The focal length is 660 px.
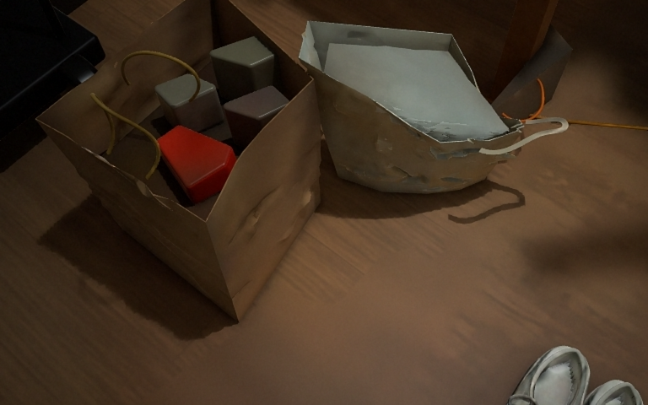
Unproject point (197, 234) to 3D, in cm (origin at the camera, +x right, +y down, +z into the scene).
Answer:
(-16.1, 4.0, 83.3)

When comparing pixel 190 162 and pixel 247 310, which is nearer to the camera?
pixel 190 162

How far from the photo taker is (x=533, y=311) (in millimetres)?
1045

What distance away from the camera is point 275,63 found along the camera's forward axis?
3.097ft

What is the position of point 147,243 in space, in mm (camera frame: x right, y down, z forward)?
(-289, 67, 1075)

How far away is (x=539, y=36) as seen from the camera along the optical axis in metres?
1.08

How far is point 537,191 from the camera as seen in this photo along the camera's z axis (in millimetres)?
1153

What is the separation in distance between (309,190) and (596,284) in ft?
1.61

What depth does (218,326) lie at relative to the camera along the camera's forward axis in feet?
3.44

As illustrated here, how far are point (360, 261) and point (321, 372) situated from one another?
197 mm

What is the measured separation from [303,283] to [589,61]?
0.72m

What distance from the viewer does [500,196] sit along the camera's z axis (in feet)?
3.77

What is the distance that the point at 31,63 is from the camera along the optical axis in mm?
1130

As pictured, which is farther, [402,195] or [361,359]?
[402,195]

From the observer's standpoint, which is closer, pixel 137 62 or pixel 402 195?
pixel 137 62

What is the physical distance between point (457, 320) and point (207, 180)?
0.46 metres

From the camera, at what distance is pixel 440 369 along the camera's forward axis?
1004 mm
